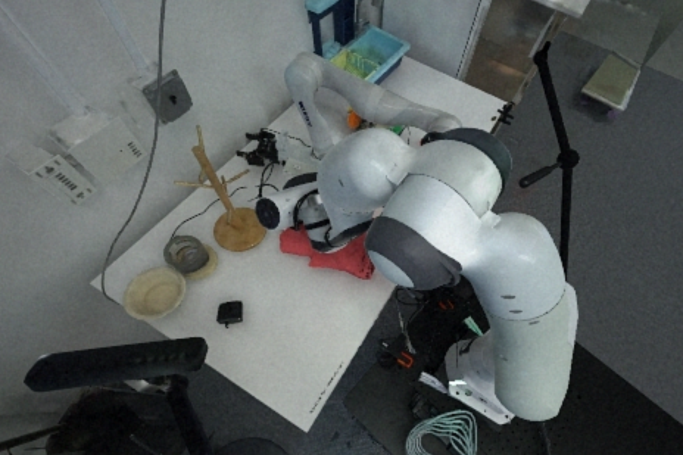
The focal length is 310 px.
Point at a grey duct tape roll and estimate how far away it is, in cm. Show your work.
Position in the image: (174, 243)
Endpoints: (172, 240), (201, 269)
Size in pixels = sqrt((201 - 172)^2 + (269 - 240)^2) = 41 px
Actual size: about 11.5 cm
Depth = focal length * actual size / size in pixels = 310 * 11.5 / 41 = 87.0 cm
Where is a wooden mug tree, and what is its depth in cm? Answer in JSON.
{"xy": [243, 234], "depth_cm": 100.6}
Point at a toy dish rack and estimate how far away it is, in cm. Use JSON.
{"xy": [343, 58], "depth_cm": 133.5}
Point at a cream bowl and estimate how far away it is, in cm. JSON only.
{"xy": [162, 290], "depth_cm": 91.5}
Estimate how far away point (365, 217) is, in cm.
52.4
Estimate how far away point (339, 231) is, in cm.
55.5
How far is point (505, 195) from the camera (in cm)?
217.2
